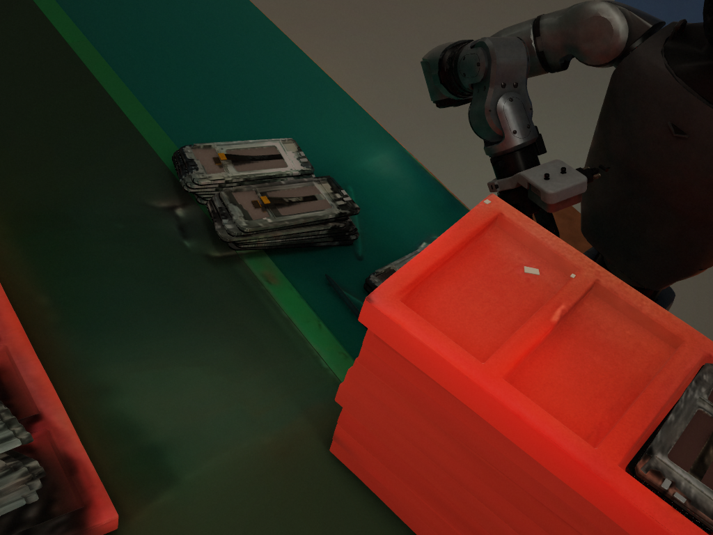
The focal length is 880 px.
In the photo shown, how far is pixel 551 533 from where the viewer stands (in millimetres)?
699

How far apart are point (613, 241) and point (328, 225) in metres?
0.348

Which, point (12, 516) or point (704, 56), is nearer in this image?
point (12, 516)

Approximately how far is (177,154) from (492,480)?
1.876 feet

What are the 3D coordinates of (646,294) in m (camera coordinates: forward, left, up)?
(1.141, -0.376, -0.035)

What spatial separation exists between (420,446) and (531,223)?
0.225m

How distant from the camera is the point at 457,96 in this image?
103.4 cm

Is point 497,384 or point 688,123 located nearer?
point 497,384

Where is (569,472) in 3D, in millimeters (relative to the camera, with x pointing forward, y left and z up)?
(634, -153, -148)

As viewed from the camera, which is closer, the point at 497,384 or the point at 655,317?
the point at 497,384

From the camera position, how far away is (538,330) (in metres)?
0.711

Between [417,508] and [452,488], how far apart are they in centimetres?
5.3

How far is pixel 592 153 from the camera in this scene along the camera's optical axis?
1035mm

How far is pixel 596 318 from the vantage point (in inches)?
29.67

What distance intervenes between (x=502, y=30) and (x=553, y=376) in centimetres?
49.0

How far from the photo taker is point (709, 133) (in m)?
0.885

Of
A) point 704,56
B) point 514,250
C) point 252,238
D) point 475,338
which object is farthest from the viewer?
point 252,238

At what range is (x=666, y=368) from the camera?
709 mm

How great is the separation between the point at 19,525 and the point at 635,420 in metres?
0.493

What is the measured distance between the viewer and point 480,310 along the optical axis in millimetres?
733

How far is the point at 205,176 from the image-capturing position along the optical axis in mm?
1040

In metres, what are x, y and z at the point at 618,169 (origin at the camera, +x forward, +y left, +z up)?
(0.989, -0.295, 0.110)

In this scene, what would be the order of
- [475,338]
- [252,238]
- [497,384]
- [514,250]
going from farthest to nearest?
1. [252,238]
2. [514,250]
3. [475,338]
4. [497,384]
